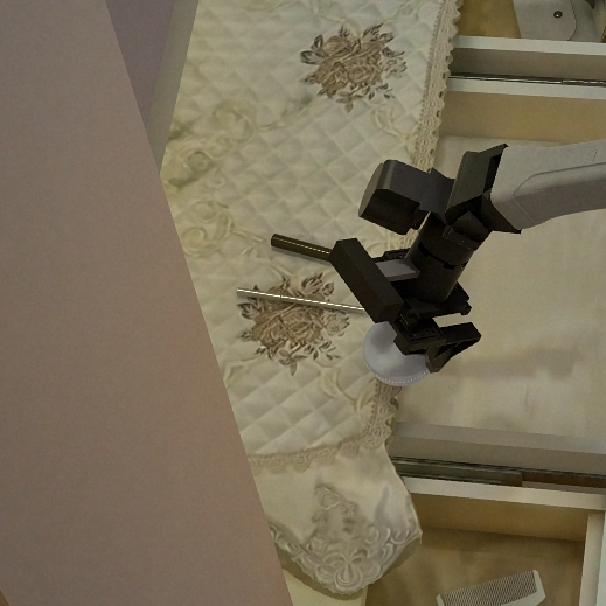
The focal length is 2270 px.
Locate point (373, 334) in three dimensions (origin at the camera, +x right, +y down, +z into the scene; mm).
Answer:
(73, 33, 2360)

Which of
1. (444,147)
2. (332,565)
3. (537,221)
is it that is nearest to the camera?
(537,221)

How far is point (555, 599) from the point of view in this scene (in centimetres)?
238.6

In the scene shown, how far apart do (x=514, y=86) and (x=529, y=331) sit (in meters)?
0.288

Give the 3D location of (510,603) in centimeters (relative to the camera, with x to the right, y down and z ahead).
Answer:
(21.8, 31.5, 238.6)

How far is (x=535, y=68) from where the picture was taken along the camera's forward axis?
2.679 meters

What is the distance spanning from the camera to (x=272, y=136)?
8.448 feet

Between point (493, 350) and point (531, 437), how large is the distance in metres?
0.188

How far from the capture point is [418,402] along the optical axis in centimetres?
253.8

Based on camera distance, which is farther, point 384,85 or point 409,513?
point 384,85

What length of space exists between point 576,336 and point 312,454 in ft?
1.231

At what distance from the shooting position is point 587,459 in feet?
7.849

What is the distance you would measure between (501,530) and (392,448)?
145 mm

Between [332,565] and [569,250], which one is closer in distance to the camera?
[332,565]

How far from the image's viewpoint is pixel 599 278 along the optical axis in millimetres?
2591

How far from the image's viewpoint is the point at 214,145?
8.458 feet

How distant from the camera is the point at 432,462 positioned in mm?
2443
